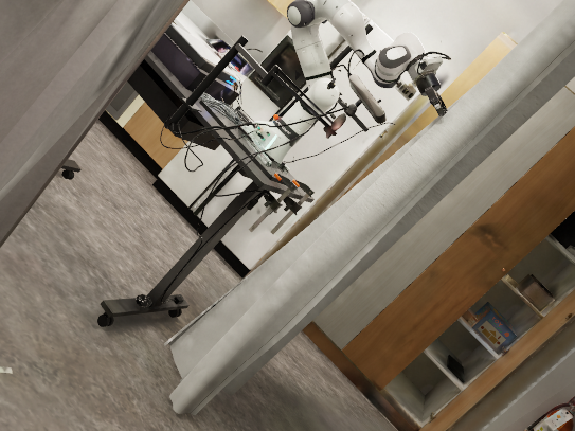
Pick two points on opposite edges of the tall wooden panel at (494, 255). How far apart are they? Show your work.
Real span: about 32.8 cm
Opposite edges: (468, 228), (509, 271)
Apparent span = sqrt((509 - 468)^2 + (271 - 228)^2) = 59 px
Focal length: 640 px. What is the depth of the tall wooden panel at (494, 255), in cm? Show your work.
Distance = focal length * real span / apparent span = 640 * 32.8 / 59 = 355.8 cm
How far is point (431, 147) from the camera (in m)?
2.155
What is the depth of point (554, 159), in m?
3.645
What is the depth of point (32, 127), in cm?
93.5
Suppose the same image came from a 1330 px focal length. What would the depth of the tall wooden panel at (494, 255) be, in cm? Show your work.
Distance = focal length * real span / apparent span = 1330 * 32.8 / 59 = 739.4 cm
